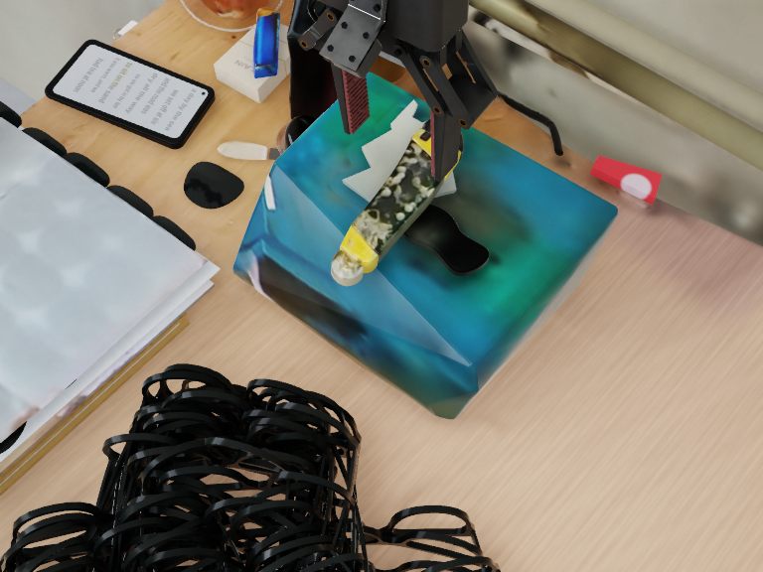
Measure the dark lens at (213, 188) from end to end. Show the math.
Real span ≈ 5.4 cm
Opposite edges: (187, 173), (234, 200)
Span in pixels = sqrt((234 - 187)^2 + (200 - 173)^2) = 54 px
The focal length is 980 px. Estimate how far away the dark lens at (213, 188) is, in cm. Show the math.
Depth = focal length * real span / span in pixels = 980 * 5.4 / 54 = 98.0 cm
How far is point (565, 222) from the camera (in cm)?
79.0
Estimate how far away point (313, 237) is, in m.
0.79
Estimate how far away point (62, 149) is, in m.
0.88
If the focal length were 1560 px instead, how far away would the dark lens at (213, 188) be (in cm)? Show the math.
Depth = focal length * real span / span in pixels = 1560 * 5.4 / 54 = 156.0 cm
